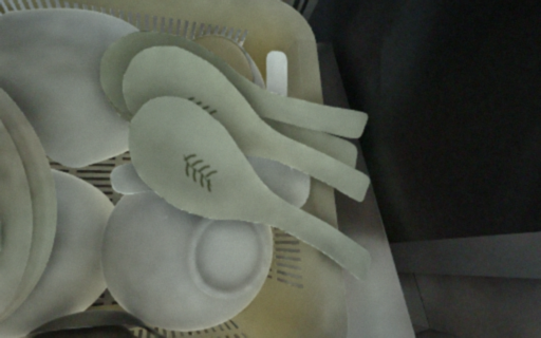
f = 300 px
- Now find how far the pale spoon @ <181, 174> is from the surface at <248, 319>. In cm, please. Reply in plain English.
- My estimate is 14.0 centimetres.
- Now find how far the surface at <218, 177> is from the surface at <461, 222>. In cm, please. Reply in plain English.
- My estimate is 21.1 centimetres.
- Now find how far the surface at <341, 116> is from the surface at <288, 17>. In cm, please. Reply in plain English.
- My estimate is 9.8 centimetres.
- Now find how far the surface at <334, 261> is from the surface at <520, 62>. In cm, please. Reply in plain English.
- My estimate is 17.9 centimetres.
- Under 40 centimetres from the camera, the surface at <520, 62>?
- Yep.
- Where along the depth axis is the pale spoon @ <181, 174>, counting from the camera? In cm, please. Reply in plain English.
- I'd say 16.3 centimetres.
